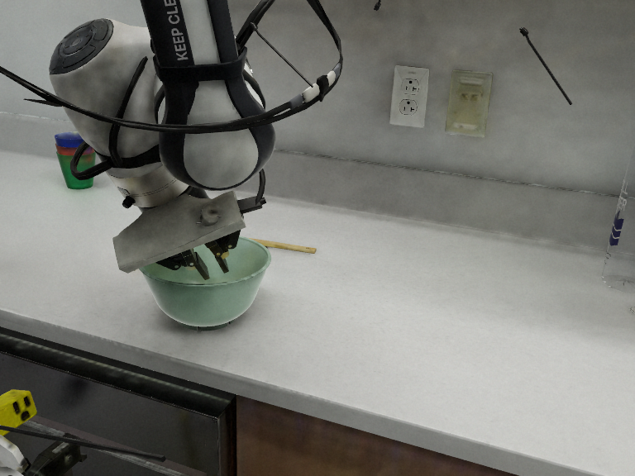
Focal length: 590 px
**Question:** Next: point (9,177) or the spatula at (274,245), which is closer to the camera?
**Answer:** The closer one is the spatula at (274,245).

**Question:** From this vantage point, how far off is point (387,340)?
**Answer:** The depth is 75.1 cm.

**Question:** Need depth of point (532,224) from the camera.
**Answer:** Depth: 110.6 cm.

